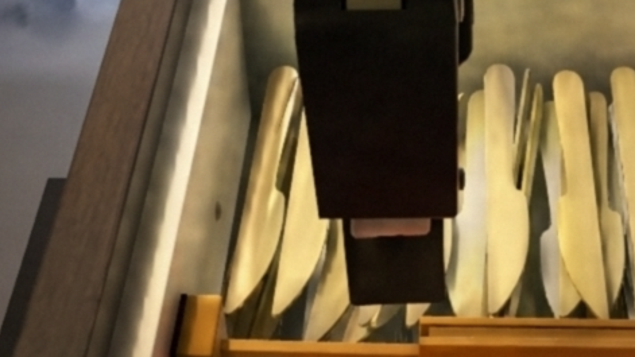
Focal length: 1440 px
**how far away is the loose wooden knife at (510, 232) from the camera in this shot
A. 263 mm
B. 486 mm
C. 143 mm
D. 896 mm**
B

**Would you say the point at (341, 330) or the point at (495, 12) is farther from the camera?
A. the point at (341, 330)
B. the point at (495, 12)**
B

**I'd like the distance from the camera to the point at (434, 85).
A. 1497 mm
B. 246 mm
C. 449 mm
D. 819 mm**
B

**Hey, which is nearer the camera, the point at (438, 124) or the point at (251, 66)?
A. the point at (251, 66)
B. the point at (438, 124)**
B

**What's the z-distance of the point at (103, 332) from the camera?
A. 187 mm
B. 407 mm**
B

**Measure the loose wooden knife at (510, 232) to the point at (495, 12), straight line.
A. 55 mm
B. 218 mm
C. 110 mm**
C

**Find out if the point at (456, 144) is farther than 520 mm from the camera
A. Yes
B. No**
B

